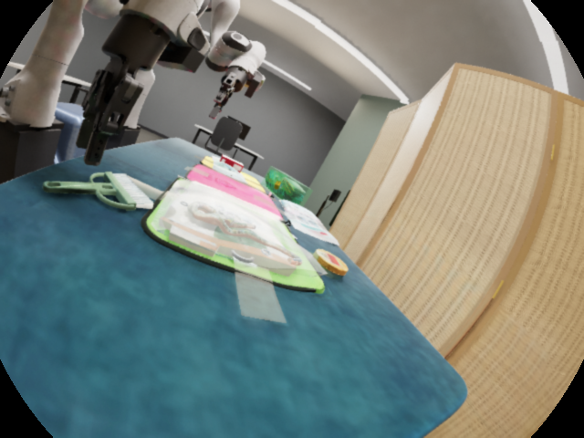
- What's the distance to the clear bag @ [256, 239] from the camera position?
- 30.5 centimeters or so.
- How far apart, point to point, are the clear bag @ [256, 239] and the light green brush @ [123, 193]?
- Estimated: 20.1 centimeters.
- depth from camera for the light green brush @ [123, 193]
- That's 24.1 centimeters.
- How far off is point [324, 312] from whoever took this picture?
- The depth is 27.9 centimeters.
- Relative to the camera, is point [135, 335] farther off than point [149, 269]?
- No.
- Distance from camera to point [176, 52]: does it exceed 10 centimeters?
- Yes.
